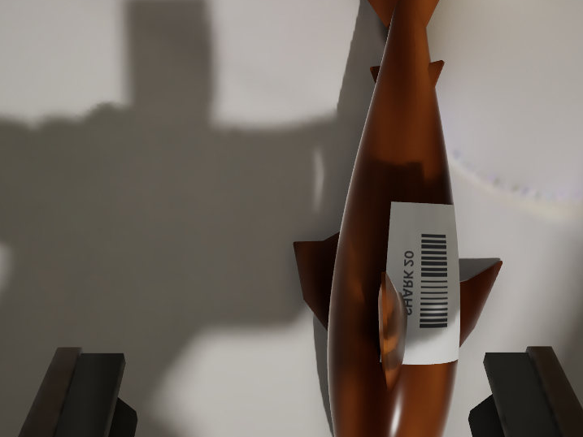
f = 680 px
What distance separates the brown wooden shark at (x=399, y=178) from the camera? Measure in centimetres. Answer in a sentence. Answer: In camera coordinates, the brown wooden shark at (x=399, y=178) has a depth of 18.5 centimetres.
Let me know how far beyond the spot at (x=551, y=381) the spot at (x=349, y=340) sits along the viewing direction. Measure in centimetres. Answer in a sentence. Answer: How much farther the spot at (x=349, y=340) is than the spot at (x=551, y=381) from the camera: 7.2 centimetres.
nearer the camera? the spot at (x=311, y=292) or the spot at (x=514, y=400)
Answer in a sentence. Answer: Looking at the spot at (x=311, y=292) and the spot at (x=514, y=400), the camera sits closer to the spot at (x=514, y=400).
Checking: how far is the brown wooden shark at (x=399, y=178) from the spot at (x=514, y=400)? Measure in centimetres. Answer in a sentence. Answer: Measured point to point, the brown wooden shark at (x=399, y=178) and the spot at (x=514, y=400) are 8.3 centimetres apart.
